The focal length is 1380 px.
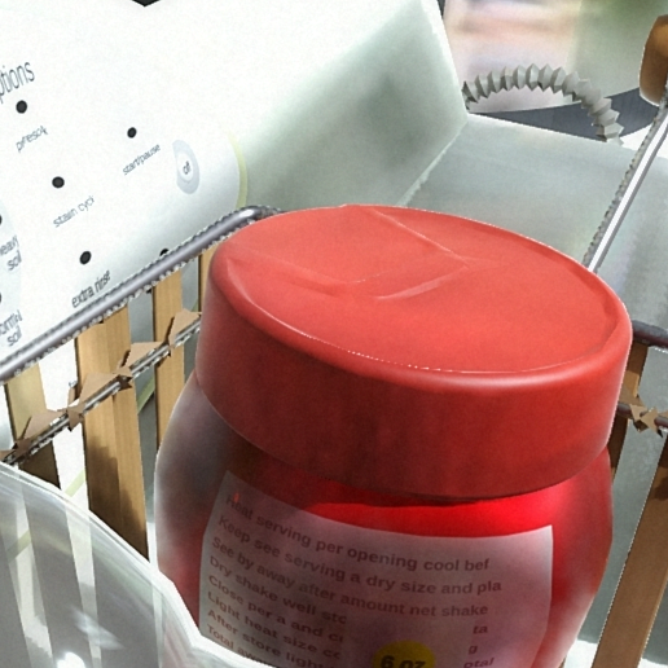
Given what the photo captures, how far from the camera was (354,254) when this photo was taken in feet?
0.698

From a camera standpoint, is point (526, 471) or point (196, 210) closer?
point (526, 471)

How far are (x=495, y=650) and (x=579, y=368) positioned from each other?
0.042 meters

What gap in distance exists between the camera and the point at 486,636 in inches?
7.62

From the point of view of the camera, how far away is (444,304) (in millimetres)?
202

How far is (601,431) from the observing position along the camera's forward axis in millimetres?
199

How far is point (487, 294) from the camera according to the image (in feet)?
0.679

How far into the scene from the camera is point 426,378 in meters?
0.179

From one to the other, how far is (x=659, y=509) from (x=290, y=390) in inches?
4.44

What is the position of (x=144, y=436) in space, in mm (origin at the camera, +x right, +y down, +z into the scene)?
(-55, 30, 399)

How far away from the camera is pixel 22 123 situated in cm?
36.9

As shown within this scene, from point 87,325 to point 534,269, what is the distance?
89 mm

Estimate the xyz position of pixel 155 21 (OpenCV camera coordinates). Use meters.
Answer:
(-0.057, -0.099, 0.442)

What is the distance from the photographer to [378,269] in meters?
0.209

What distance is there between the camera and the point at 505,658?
198mm

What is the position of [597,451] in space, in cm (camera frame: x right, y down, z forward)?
(3.8, 1.7, 20.0)

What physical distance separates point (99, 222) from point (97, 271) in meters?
0.015

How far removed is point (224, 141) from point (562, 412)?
299 millimetres

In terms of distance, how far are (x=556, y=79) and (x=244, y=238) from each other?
2.029 ft
